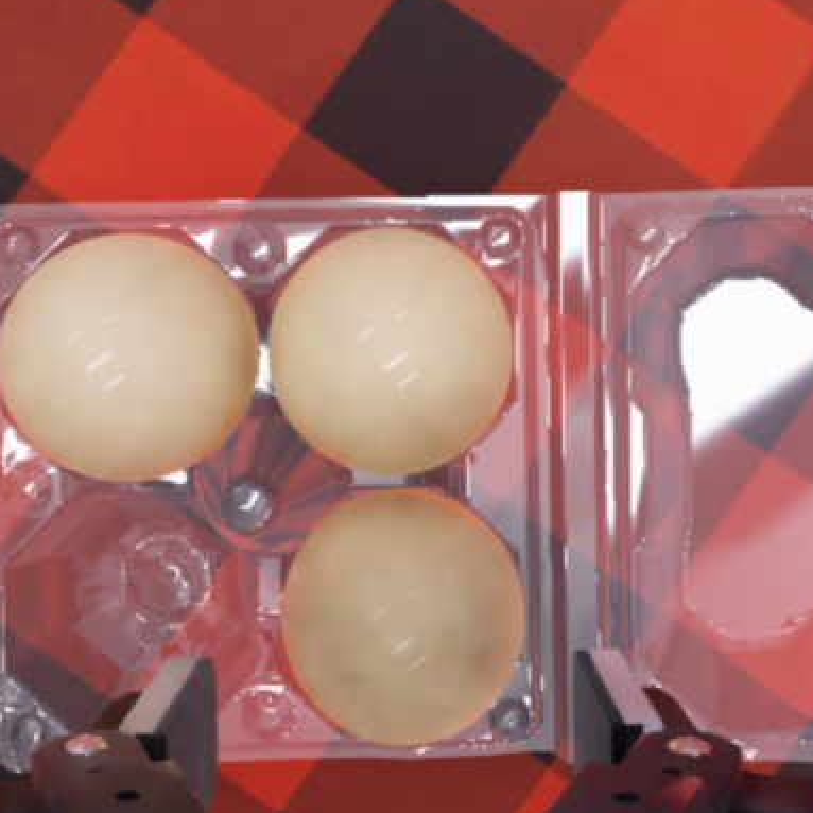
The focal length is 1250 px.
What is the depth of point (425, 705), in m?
0.201
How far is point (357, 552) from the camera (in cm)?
20.9
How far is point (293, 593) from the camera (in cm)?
21.7
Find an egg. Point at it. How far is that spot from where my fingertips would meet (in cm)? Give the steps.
Where the fingertips would meet: pixel (395, 698), depth: about 19.6 cm
Egg: pixel (406, 597), depth: about 20.1 cm
Ahead = object depth - fingertip depth = 20.1 - 19.6 = 0.5 cm
Right of the fingertips: about 0.2 cm
Down from the fingertips: about -1.5 cm
Straight-line distance = sqrt(ahead^2 + right^2 + down^2) = sqrt(0.5^2 + 0.2^2 + (-1.5)^2) = 1.6 cm
